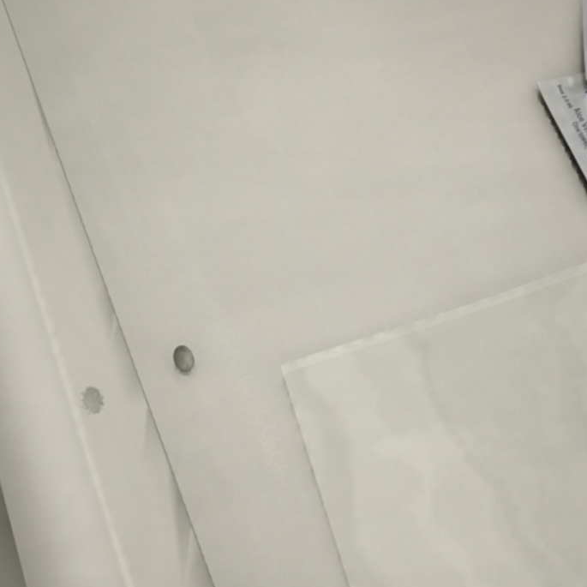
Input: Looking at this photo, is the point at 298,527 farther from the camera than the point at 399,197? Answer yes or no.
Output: no
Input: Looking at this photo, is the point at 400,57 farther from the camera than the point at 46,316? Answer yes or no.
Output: yes
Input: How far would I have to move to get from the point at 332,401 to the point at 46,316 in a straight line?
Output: 113 mm
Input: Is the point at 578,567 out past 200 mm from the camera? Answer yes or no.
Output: yes
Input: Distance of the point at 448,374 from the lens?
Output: 329 mm
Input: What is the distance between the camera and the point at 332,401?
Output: 332 mm
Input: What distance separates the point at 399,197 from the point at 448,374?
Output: 70 mm
